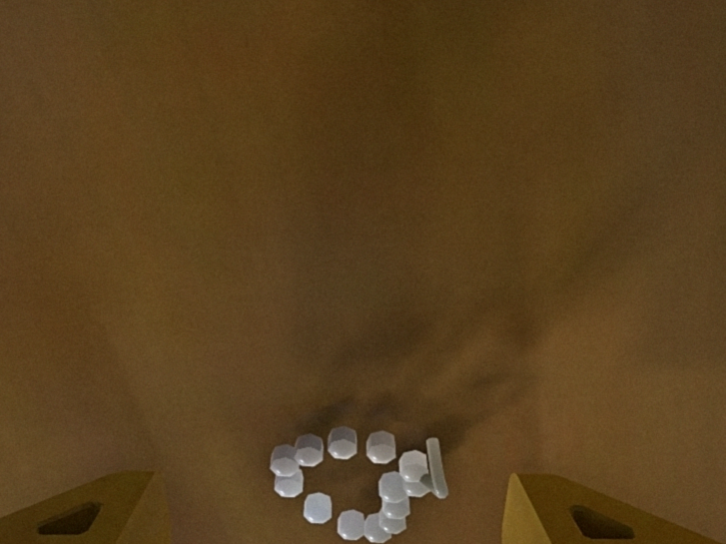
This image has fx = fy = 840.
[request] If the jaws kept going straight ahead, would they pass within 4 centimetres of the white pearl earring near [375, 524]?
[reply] yep
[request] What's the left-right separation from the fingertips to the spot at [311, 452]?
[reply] left 0.3 centimetres
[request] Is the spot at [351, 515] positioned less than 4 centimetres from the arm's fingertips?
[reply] yep
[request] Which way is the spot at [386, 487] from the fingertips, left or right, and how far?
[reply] right 0.7 centimetres
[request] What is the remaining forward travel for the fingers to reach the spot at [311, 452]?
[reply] 1.1 centimetres
